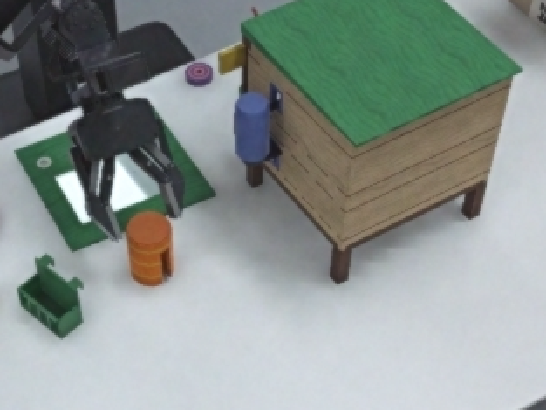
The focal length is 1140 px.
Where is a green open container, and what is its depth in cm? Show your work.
Position in the image: (56, 304)
Edges: (31, 277), (83, 320)
Size in the image = √((83 - 31)² + (320 - 277)²) = 67 px
Physical size ≈ 7.1 cm
Distance from the camera = focal length · physical size / size in the image = 1140 · 7.1 / 67 = 120.8 cm
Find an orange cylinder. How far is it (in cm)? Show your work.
Position in the image: (145, 241)
Edges: (147, 211), (152, 285)
Size in the image = √((152 - 147)² + (285 - 211)²) = 74 px
Physical size ≈ 8.0 cm
Distance from the camera = focal length · physical size / size in the image = 1140 · 8.0 / 74 = 123.2 cm
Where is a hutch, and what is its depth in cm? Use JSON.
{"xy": [421, 88], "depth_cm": 105.9}
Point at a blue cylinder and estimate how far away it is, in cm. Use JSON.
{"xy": [255, 105], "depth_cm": 111.4}
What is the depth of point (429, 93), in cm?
105.4
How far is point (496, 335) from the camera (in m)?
1.13
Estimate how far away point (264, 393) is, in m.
1.10
